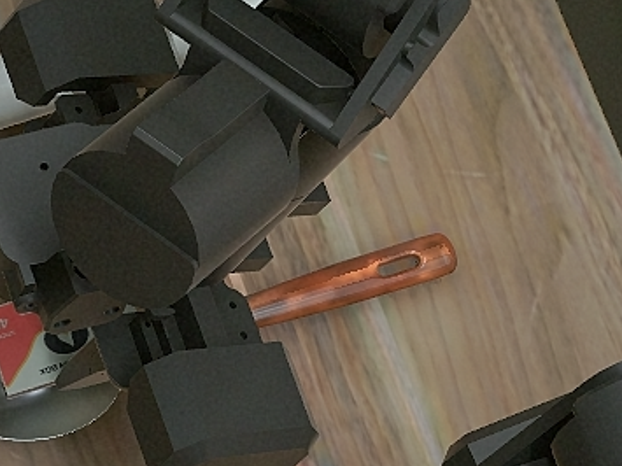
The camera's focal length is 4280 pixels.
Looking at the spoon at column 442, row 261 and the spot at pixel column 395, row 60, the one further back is the spoon at column 442, row 261.
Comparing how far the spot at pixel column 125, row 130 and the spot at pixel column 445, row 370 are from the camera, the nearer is the spot at pixel column 125, row 130.
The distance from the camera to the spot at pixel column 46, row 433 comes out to 159 centimeters.
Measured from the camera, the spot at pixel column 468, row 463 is 141 centimeters away.
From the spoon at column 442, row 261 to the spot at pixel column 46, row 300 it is 23 centimeters.
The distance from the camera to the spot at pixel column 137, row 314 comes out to 150 centimeters.
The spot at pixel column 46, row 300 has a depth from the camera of 144 centimeters.
